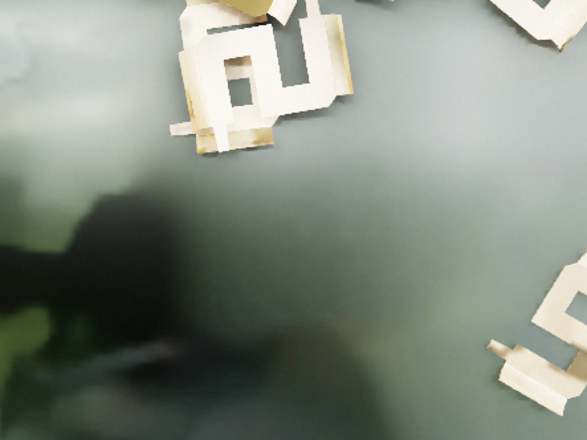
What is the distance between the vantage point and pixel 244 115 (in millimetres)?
131

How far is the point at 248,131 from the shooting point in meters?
0.13

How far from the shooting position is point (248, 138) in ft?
0.43

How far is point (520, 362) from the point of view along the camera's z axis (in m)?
0.13

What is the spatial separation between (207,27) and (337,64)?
24 mm

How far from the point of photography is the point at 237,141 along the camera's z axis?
131mm

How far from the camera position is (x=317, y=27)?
5.01 inches

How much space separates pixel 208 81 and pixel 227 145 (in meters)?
0.01

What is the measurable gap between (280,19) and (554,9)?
4.8cm

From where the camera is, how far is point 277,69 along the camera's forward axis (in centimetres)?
12.7

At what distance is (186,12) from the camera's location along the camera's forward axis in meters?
0.13

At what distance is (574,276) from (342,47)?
2.31 inches

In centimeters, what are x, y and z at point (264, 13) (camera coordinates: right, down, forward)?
(-0.5, -3.5, 12.6)

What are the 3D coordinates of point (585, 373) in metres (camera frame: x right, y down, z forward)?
(0.054, 0.028, 0.133)

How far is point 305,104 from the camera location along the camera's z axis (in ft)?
0.42

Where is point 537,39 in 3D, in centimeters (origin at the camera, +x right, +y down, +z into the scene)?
(4.2, -3.1, 13.0)
